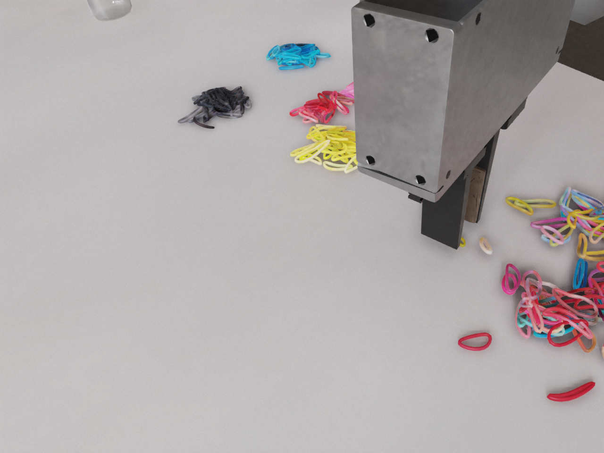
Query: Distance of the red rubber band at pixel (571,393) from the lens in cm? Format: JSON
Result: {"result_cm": 27.5}
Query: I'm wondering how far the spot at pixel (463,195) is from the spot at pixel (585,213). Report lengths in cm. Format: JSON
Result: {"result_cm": 11.5}
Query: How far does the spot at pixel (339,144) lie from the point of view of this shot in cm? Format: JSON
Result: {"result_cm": 43.1}
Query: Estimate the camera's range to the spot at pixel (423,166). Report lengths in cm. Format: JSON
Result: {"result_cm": 23.1}
